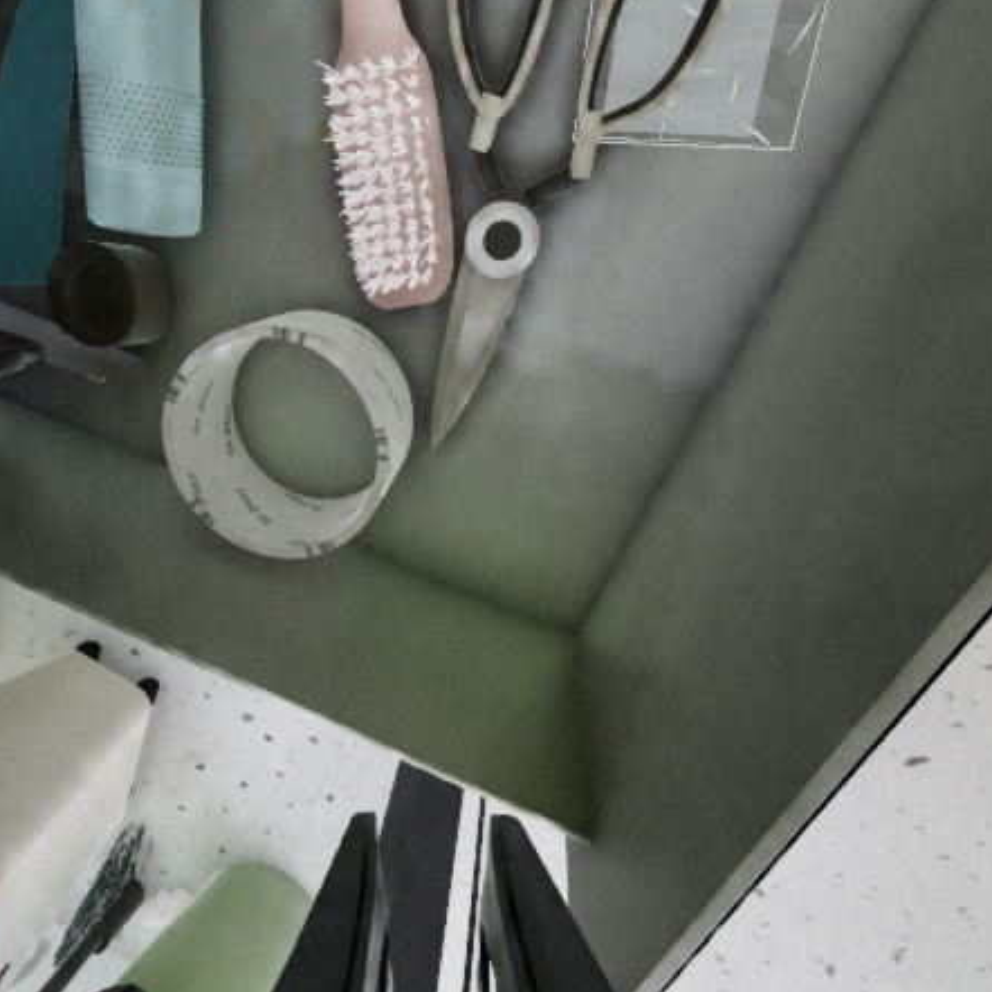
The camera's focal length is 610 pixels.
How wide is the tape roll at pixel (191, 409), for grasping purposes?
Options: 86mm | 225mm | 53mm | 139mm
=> 86mm
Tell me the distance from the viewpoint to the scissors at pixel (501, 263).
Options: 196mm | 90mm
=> 196mm
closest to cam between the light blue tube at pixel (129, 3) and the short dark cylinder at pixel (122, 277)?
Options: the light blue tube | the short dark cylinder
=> the light blue tube
